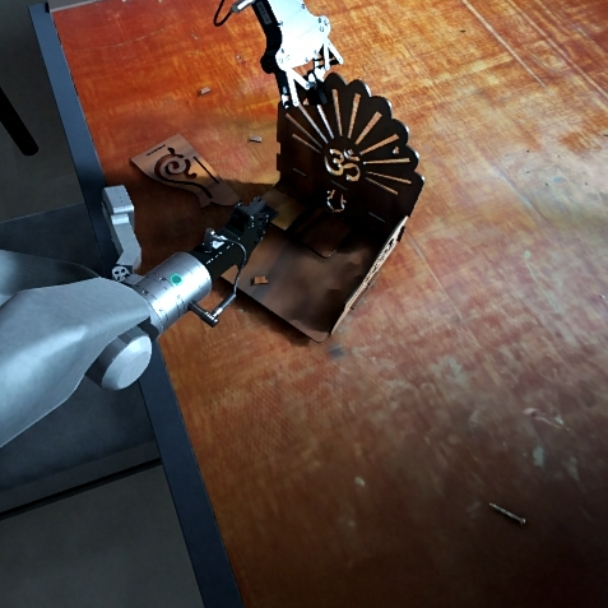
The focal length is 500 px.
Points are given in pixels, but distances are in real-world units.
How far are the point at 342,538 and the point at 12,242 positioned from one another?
2.470 feet

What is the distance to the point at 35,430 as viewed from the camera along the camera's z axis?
76.2 centimetres

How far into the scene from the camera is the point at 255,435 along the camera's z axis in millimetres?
566

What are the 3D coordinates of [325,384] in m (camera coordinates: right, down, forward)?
(0.025, 0.093, 0.592)

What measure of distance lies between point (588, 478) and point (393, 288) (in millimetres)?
301

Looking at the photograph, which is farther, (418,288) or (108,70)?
(108,70)

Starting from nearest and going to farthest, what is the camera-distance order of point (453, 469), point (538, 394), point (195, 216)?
point (453, 469) < point (538, 394) < point (195, 216)

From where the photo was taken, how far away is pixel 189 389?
1.915ft

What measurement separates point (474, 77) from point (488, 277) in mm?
378

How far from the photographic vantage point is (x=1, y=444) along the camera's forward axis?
31.1 centimetres

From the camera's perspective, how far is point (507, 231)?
2.257ft

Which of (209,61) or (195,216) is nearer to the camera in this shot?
(195,216)

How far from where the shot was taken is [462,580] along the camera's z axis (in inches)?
20.40

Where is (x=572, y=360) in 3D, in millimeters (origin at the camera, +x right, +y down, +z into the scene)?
(329, 67, 616)

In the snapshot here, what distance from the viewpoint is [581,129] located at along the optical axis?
0.771 metres

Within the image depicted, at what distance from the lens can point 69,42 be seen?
806 mm

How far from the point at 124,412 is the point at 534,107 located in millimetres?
809
